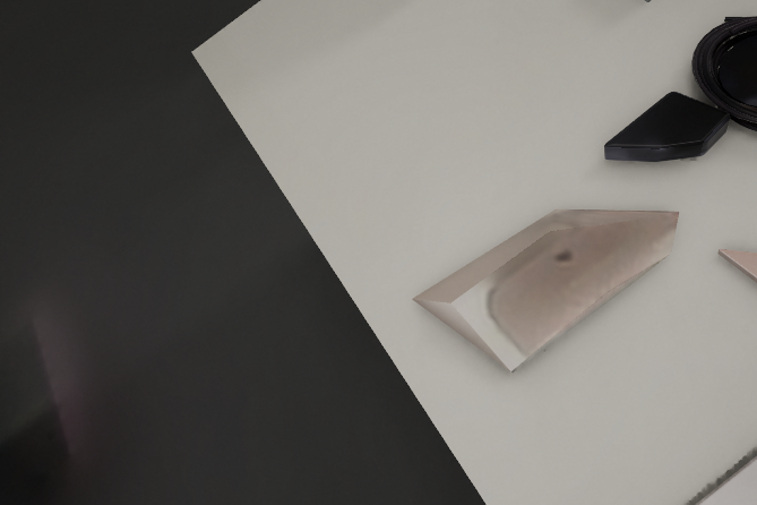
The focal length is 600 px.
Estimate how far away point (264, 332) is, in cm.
134.3
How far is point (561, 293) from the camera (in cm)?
40.1
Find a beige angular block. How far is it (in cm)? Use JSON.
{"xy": [566, 264], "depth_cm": 40.3}
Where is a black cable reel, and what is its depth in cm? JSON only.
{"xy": [754, 95], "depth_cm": 42.4}
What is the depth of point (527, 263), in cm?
40.7
